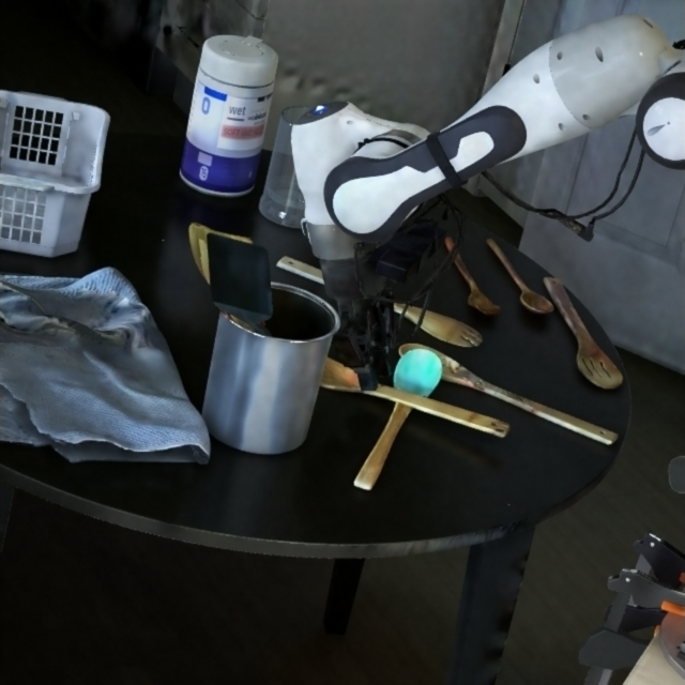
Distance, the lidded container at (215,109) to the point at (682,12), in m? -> roughly 1.52 meters
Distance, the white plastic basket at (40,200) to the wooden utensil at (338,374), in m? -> roughly 0.54 meters
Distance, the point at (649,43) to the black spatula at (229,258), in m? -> roughly 0.51 meters
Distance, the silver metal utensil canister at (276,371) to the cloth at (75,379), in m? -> roughly 0.25 meters
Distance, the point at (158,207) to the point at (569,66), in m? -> roughly 0.87 meters
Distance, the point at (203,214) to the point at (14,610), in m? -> roughly 0.78 meters
